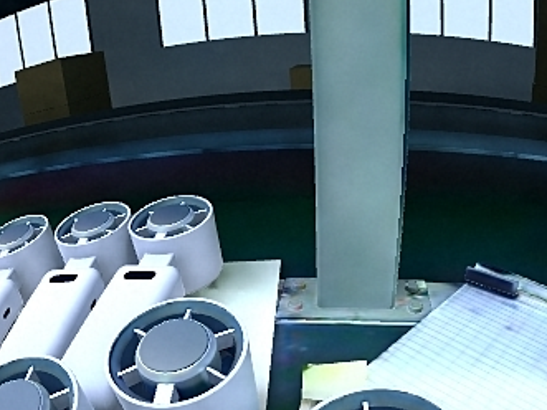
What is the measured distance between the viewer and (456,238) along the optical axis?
1.145ft

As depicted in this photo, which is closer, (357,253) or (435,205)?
(357,253)

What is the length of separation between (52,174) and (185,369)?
2.173 ft

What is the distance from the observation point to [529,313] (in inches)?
9.21

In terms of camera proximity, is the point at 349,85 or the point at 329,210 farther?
the point at 329,210

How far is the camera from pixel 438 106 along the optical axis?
1065 mm

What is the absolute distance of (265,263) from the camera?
0.316 metres

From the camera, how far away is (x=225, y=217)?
41.9 centimetres

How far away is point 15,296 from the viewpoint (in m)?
0.252

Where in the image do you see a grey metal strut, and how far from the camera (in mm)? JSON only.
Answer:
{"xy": [357, 60], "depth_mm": 205}

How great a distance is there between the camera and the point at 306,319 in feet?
0.822

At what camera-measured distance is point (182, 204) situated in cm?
30.2

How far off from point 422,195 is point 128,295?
0.330 m

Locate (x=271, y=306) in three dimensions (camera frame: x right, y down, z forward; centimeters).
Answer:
(-0.1, 6.2, 26.3)

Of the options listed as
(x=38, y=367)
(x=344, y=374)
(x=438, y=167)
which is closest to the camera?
(x=38, y=367)

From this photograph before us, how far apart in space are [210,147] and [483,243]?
45.0cm

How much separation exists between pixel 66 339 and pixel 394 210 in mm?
187

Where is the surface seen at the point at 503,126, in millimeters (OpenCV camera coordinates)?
(482, -190, 846)
